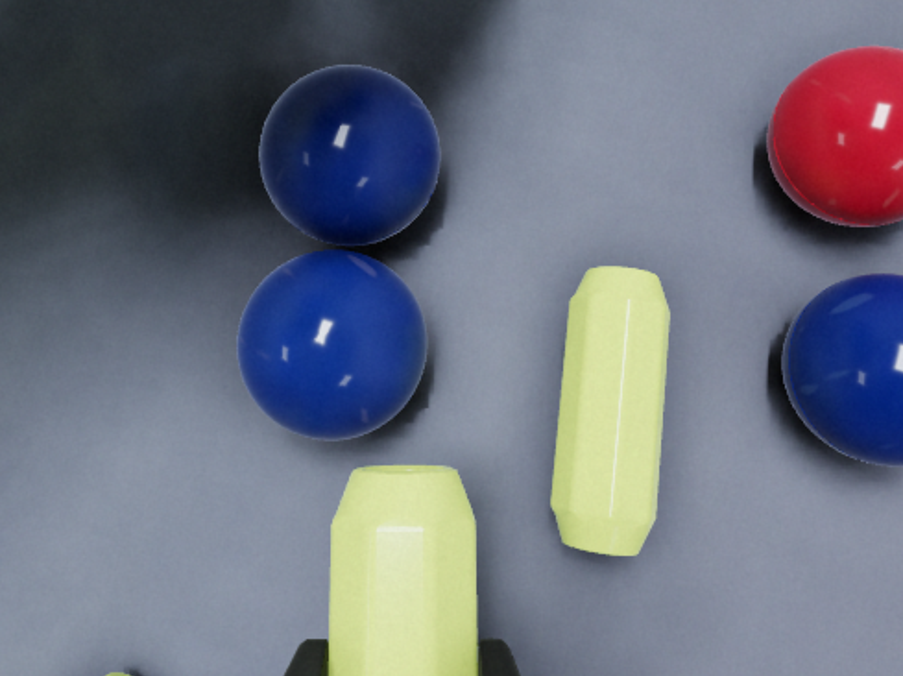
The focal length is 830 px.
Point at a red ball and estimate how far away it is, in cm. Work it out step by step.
Pixel: (866, 139)
Opposite edges: (867, 46), (867, 227)
Apparent span = 227 - 46 = 181 px
Actual span ~ 3.3 cm
Depth = focal length * actual span / apparent span = 830 * 3.3 / 181 = 15.1 cm
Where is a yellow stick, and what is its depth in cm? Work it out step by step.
Pixel: (396, 606)
Opposite edges: (329, 646), (478, 646)
Apparent span = 478 - 329 = 149 px
Actual span ~ 1.8 cm
Depth = focal length * actual span / apparent span = 830 * 1.8 / 149 = 10.0 cm
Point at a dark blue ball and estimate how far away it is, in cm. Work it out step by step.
Pixel: (900, 340)
Opposite edges: (890, 273), (890, 467)
Apparent span = 467 - 273 = 194 px
Actual span ~ 3.3 cm
Depth = focal length * actual span / apparent span = 830 * 3.3 / 194 = 14.1 cm
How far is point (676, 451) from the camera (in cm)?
16.5
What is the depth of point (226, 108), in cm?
18.0
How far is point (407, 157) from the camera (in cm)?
14.7
